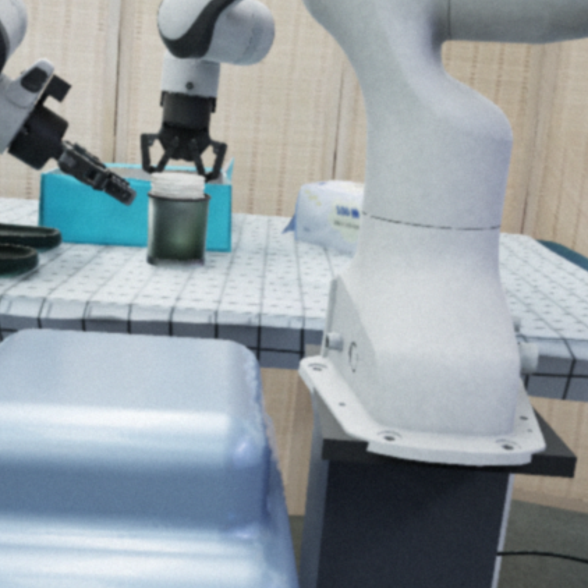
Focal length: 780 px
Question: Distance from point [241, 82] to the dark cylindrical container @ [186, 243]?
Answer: Estimated: 70.4 cm.

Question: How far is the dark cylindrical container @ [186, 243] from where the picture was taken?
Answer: Close to 102.4 cm.

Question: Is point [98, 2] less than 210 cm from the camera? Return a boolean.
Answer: True

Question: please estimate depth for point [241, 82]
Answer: The camera is 161.9 cm from point [241, 82].

